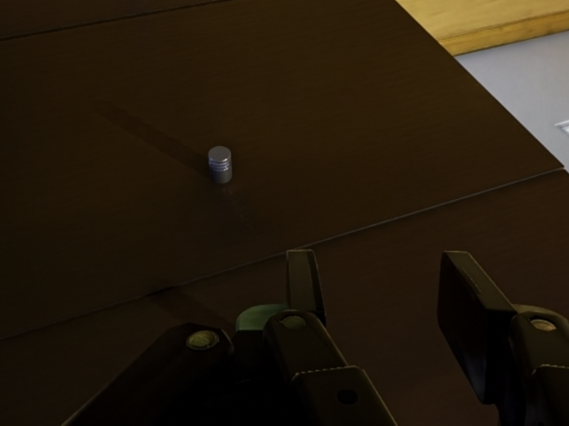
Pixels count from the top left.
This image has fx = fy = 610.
**Question:** In the direction the gripper is pointing, how far off is the surface at column 0, row 31?
**Answer:** 10.6 inches

**Question:** So if I just push forward from here, do I pass within 1 inch of the surface at column 386, row 305? Write 1 for yes and 0 for no.
**Answer:** 0

**Question:** Operator question: how far should I jog the arm left/right and up/down to center on the surface at column 0, row 31?
**Answer:** left: 8.3 inches, then up: 2.2 inches

**Question:** How far is the surface at column 491, row 212 beyond where the jaws currently end, along the gripper axis?
**Answer:** 5.2 inches

**Question:** The surface at column 491, row 212 is on the left or the right of the end effector?
**Answer:** right

**Question:** Along the line the hand is pointing, how far ahead of the fingertips does the surface at column 386, row 305 lie?
**Answer:** 3.4 inches

